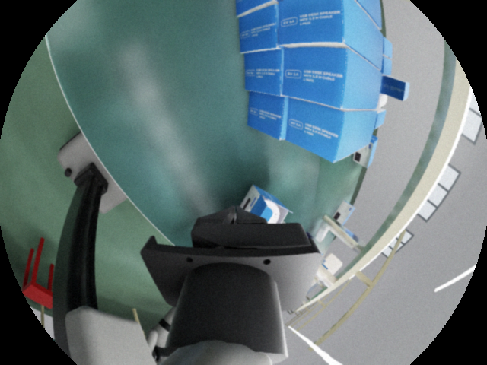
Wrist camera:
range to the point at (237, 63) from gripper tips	28.5 centimetres
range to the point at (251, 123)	36.0 centimetres
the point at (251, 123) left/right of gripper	right
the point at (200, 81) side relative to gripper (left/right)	left
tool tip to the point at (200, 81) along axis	15.4 centimetres
